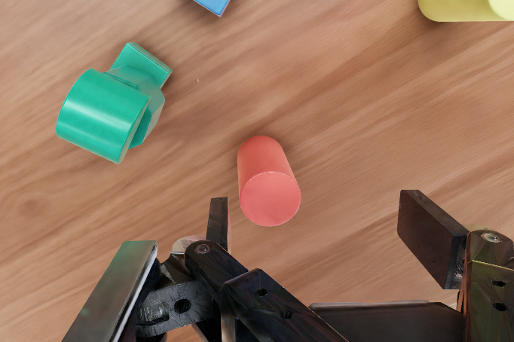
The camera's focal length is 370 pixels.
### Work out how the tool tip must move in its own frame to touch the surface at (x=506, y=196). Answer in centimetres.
Shift 14.7 cm right, 3.0 cm down and 7.4 cm forward.

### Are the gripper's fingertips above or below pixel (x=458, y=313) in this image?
In the image, the gripper's fingertips are above pixel (x=458, y=313).

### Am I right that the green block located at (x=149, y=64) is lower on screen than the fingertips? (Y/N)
N.

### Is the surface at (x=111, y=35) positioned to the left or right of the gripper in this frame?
The surface at (x=111, y=35)? left.

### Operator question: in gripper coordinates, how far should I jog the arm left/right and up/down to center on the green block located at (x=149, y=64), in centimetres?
You'd move 8.1 cm left and 5.8 cm up.

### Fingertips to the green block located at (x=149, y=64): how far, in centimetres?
11.4 cm away.

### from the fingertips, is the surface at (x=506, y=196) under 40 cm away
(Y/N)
Y.

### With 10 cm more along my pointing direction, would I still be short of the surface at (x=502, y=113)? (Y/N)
N.

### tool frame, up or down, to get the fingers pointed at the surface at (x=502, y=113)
In the end effector's frame, the vertical direction toward the surface at (x=502, y=113) is up.

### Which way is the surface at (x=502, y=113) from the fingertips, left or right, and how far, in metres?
Probably 0.132 m right.

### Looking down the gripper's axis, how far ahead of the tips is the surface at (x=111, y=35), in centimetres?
7.3 cm forward.

